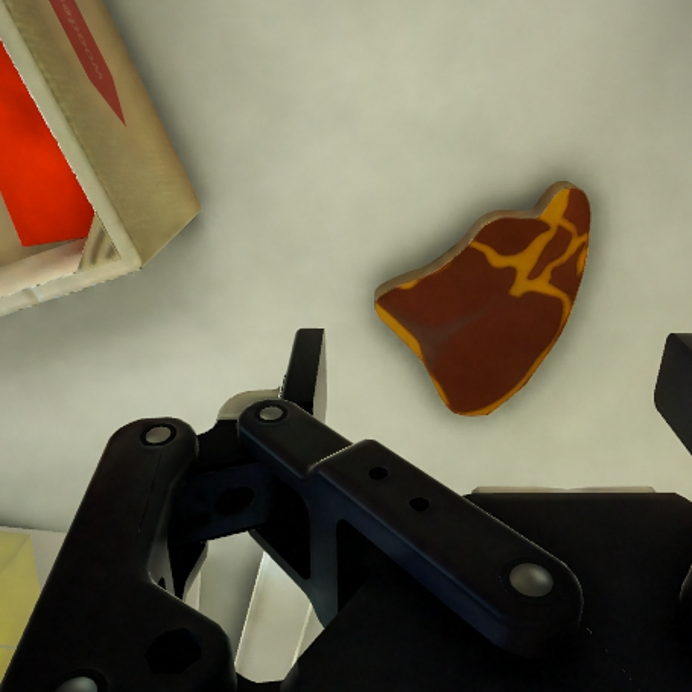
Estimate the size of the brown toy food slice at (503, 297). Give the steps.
Actual span: about 7.4 cm
Endpoints: (420, 360), (590, 233)
Span in the image = sqrt((590 - 420)^2 + (360 - 233)^2) = 212 px
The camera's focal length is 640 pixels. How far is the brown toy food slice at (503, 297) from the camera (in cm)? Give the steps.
Distance = focal length * actual span / span in the image = 640 * 7.4 / 212 = 22.3 cm
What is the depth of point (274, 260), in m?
0.230
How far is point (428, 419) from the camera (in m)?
0.259
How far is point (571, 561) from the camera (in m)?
0.087
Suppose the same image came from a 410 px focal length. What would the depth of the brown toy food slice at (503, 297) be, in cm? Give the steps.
Distance = focal length * actual span / span in the image = 410 * 7.4 / 212 = 14.3 cm
